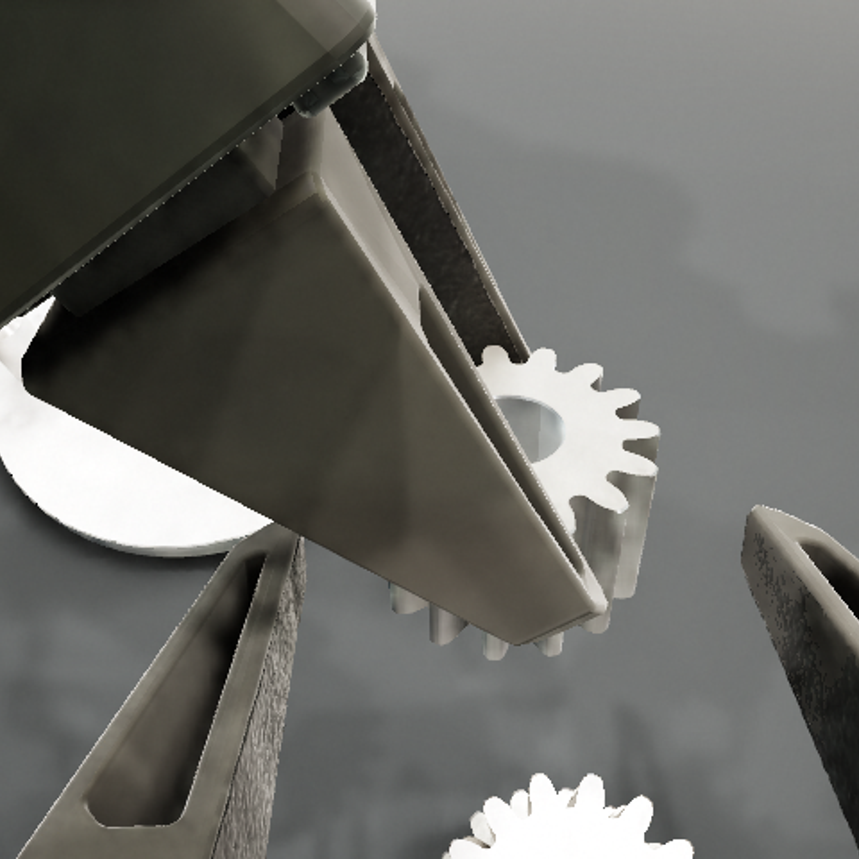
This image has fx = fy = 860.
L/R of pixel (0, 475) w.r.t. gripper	left
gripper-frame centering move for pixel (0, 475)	left: 146 millimeters; down: 72 millimeters
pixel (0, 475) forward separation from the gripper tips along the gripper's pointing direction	124 millimeters
